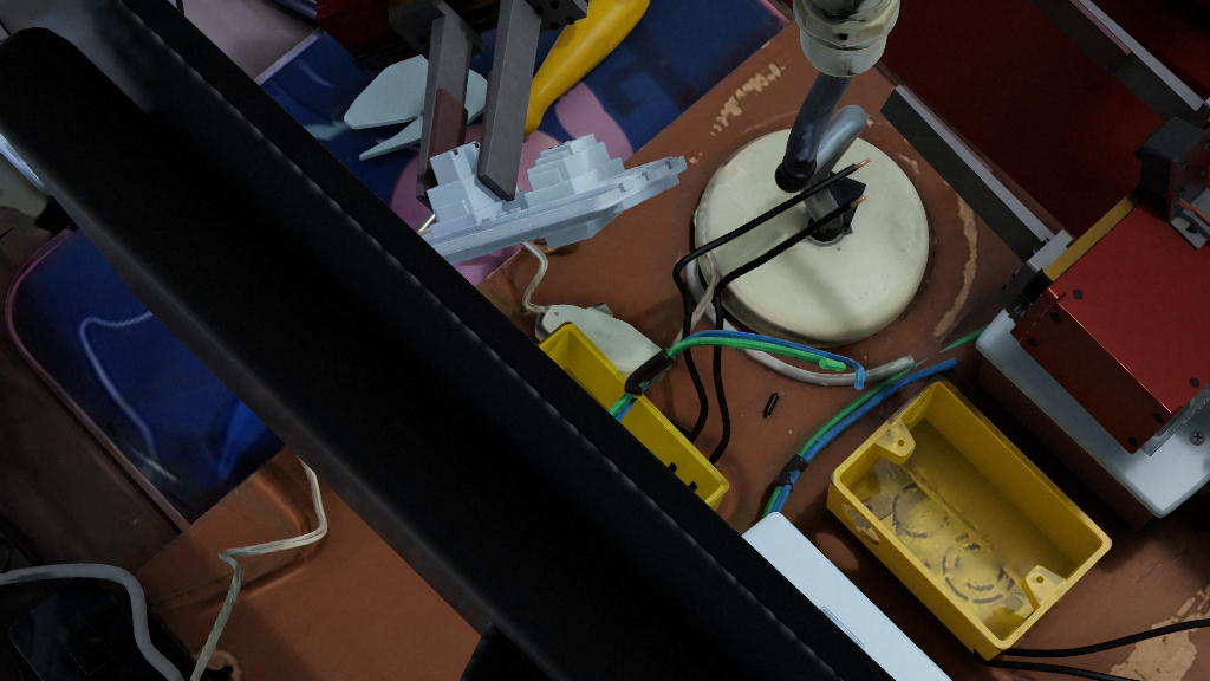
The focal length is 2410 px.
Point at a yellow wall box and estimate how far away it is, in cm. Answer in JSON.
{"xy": [924, 491], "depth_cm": 111.9}
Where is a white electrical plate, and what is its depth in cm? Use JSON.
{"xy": [480, 219], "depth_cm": 97.9}
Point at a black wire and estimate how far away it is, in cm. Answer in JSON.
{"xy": [827, 219], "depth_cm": 103.1}
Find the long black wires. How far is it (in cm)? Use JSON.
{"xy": [1043, 654], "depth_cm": 107.4}
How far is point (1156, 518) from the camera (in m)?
1.126
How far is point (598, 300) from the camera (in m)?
1.155
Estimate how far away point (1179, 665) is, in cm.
110.0
